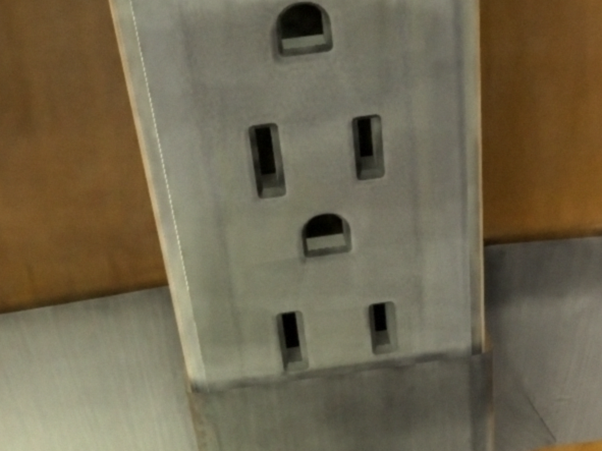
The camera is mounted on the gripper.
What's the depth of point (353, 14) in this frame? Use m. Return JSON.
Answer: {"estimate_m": 0.129}
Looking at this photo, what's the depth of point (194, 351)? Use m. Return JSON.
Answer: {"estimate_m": 0.153}
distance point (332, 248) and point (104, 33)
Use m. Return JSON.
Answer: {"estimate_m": 0.044}
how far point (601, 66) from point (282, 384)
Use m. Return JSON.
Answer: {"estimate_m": 0.068}
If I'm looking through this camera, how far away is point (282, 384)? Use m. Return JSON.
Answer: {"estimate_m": 0.155}
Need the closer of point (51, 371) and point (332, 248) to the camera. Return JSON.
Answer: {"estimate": "point (332, 248)"}
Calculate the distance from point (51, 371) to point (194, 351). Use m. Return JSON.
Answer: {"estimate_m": 0.041}
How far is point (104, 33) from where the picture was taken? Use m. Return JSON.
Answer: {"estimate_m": 0.156}
